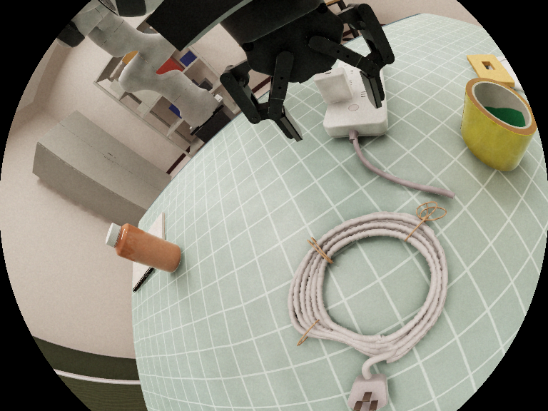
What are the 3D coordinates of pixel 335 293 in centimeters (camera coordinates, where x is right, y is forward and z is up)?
(6.0, 16.7, -8.7)

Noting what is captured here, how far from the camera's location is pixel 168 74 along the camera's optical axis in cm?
46.4

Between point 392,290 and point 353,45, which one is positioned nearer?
point 392,290

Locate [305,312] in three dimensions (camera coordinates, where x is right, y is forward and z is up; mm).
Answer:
(32, 167, -106)

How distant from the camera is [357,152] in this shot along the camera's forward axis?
212 millimetres

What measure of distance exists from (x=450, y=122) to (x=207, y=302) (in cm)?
43.2

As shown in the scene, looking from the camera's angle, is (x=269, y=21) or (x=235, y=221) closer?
(x=269, y=21)

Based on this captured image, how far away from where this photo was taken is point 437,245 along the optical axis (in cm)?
11.9

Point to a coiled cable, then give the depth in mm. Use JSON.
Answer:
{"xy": [366, 399], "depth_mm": 77}

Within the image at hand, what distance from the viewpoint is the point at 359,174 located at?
0.685ft

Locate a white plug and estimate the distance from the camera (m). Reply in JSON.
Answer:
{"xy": [333, 90], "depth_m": 0.228}

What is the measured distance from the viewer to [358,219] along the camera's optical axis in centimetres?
17.5

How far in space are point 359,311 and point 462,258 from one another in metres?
0.113

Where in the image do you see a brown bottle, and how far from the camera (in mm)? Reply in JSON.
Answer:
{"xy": [149, 252], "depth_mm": 276}

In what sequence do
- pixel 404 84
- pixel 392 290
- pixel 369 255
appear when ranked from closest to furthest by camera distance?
pixel 392 290, pixel 369 255, pixel 404 84

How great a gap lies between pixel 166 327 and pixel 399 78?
638 millimetres

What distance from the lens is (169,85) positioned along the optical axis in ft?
1.594

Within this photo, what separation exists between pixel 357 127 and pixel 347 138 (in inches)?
1.22

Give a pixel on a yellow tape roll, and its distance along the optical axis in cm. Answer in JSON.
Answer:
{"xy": [470, 133], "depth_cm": 11.7}

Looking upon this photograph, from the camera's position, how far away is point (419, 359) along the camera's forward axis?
90mm

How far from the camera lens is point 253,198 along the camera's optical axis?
0.956 ft
